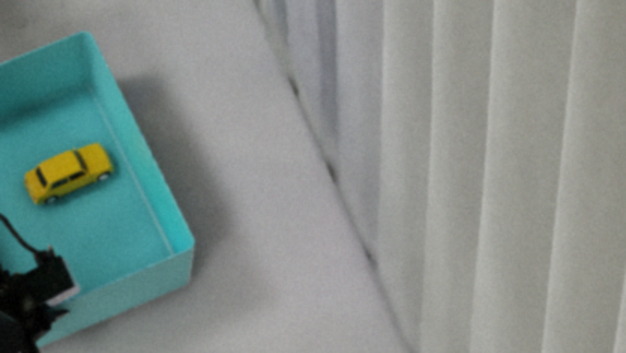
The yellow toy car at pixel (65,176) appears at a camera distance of 3.8 metres.
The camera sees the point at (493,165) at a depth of 2.9 metres.
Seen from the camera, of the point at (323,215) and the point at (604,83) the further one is the point at (323,215).
